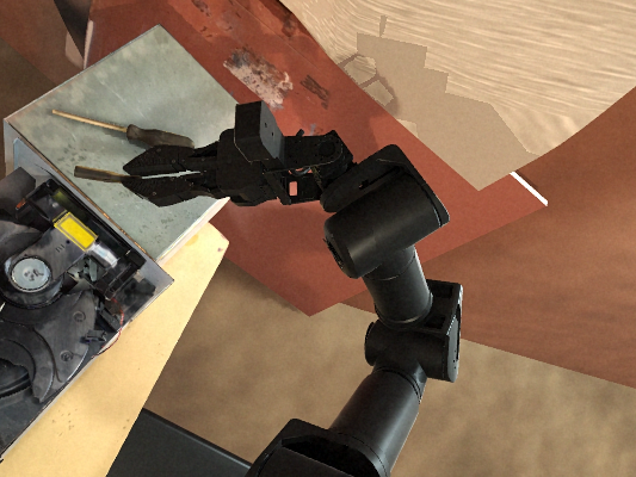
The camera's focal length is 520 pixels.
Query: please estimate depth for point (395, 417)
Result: Roughly 623 millimetres.
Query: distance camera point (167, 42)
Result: Roughly 845 millimetres.
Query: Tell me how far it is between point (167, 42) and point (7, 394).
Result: Roughly 564 millimetres.
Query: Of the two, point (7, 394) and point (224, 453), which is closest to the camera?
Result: Point (7, 394).
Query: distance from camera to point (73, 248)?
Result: Roughly 690 millimetres.
